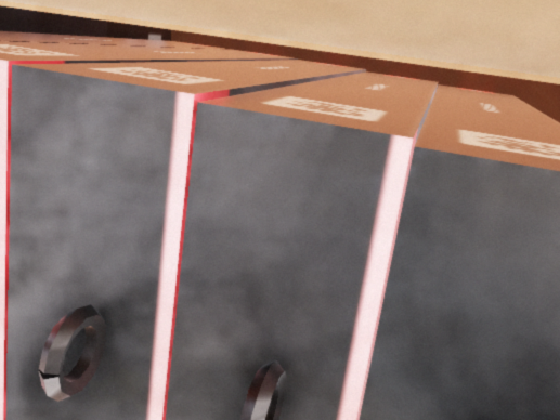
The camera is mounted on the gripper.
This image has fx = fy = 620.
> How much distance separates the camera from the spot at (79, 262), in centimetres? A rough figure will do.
Maybe 9 cm.
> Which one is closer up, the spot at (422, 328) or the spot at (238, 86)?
The spot at (422, 328) is the nearer one.
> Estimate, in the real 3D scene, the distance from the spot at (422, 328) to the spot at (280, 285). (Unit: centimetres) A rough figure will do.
Best guess: 2 cm.
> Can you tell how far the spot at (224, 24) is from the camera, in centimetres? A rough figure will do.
Approximately 7 cm.
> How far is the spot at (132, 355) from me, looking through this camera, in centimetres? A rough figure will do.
9 cm, roughly.
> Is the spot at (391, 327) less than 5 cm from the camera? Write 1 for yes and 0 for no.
0
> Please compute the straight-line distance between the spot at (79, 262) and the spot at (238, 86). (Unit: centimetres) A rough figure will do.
Roughly 4 cm in a straight line.
